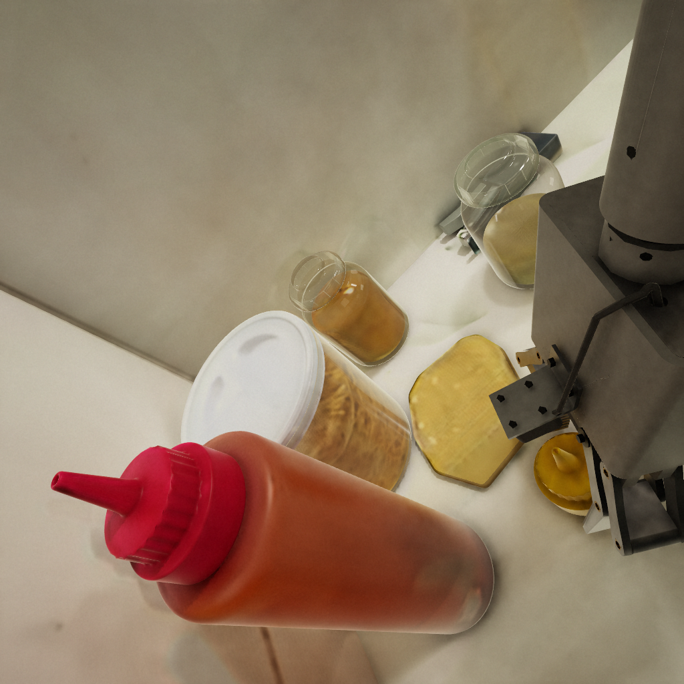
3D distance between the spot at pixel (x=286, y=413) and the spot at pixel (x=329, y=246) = 218 mm
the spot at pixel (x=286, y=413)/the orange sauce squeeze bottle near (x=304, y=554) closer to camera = The orange sauce squeeze bottle near (x=304, y=554)
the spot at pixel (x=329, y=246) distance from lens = 472 mm
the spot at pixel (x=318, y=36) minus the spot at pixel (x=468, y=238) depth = -107 mm
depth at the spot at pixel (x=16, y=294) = 371 mm
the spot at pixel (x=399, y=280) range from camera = 533 mm
